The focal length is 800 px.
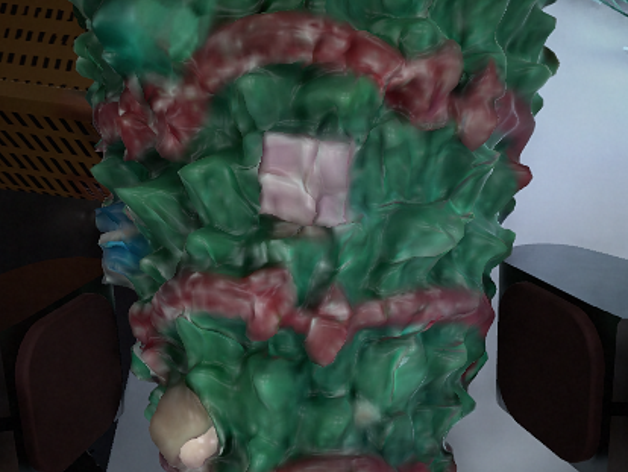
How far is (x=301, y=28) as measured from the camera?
12.4 cm

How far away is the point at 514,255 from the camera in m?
0.168

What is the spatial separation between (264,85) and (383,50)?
20mm

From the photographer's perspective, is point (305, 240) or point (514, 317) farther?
point (514, 317)

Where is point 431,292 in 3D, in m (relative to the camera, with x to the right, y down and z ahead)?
(0.021, 0.010, 0.141)

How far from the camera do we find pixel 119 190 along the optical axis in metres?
0.141

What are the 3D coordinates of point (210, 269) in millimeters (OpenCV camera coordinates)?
(-18, 6, 136)

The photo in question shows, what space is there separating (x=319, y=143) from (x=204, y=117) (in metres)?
0.023

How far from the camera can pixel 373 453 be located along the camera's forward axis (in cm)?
14.0

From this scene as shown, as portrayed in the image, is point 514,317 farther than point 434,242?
Yes

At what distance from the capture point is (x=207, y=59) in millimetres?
132

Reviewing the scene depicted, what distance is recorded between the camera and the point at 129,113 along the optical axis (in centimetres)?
14.5

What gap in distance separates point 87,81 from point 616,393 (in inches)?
42.21

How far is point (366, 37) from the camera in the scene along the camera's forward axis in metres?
0.128

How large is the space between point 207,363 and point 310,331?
21 mm

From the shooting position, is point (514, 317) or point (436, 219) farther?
point (514, 317)

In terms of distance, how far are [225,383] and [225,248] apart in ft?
0.078

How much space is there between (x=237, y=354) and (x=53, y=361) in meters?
0.034

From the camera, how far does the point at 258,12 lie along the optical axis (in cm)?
13.1

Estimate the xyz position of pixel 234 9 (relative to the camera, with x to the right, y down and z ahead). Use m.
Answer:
(-0.013, -0.037, 0.131)

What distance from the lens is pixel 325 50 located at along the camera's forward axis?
12.6cm
